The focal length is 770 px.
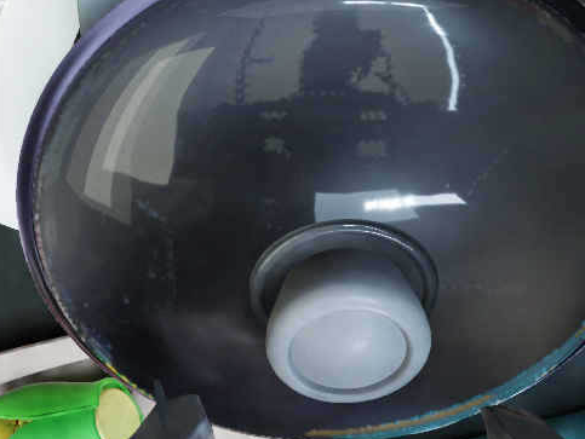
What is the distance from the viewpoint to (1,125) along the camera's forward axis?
0.199m

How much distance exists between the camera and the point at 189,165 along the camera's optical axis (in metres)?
0.121

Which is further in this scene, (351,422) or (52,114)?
(351,422)

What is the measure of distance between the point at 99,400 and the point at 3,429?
43 mm

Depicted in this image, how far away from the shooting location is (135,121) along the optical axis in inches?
4.65

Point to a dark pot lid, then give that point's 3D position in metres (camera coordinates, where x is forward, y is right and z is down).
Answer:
(330,250), at (0.127, 0.006, 0.005)

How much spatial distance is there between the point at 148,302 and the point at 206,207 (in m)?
0.025

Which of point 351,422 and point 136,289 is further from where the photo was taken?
point 351,422

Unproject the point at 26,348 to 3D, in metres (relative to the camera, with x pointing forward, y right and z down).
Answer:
(0.281, -0.098, 0.048)

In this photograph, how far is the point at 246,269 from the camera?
131 millimetres

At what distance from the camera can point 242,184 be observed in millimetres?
122

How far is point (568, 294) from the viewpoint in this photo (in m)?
0.139

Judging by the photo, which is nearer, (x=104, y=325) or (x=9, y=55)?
(x=104, y=325)

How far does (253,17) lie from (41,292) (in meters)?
0.073

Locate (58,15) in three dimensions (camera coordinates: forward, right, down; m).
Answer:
(0.181, -0.055, -0.048)

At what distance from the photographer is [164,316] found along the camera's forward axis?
14.0 cm

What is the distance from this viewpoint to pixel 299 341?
0.122 m
